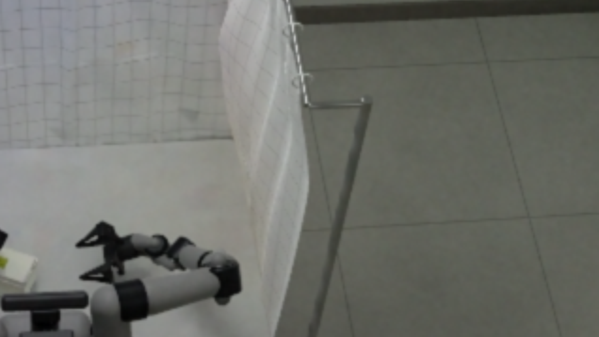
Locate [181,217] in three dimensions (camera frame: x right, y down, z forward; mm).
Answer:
(-288, 120, 4450)

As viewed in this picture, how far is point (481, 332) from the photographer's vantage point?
5231 mm

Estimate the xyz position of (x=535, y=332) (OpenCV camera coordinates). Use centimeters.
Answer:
(67.7, 46.9, 525.2)

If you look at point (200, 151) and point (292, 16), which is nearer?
point (292, 16)

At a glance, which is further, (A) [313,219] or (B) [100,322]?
(A) [313,219]

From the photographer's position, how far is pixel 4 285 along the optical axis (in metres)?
4.21

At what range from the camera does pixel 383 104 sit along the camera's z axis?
5.68m

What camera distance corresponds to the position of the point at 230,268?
389.8 centimetres

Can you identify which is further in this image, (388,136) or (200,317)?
(388,136)

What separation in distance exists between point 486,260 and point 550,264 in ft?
0.63

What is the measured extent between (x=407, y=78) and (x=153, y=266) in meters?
1.64

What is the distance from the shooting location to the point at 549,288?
5.34 metres

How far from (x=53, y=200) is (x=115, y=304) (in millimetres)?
724

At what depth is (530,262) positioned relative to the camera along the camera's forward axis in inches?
212.27

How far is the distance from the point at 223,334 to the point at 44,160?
2.141 feet

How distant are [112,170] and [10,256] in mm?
408

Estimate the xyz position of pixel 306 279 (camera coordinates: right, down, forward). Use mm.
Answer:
(19, 321, 5267)

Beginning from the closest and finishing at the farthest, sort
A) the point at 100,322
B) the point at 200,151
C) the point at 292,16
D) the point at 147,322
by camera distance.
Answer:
the point at 292,16 < the point at 100,322 < the point at 147,322 < the point at 200,151

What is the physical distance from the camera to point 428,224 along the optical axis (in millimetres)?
5429

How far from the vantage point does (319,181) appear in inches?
215.59

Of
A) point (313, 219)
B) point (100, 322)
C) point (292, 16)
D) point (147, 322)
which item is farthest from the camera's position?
point (313, 219)

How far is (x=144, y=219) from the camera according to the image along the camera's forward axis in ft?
14.55

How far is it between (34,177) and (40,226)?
146mm
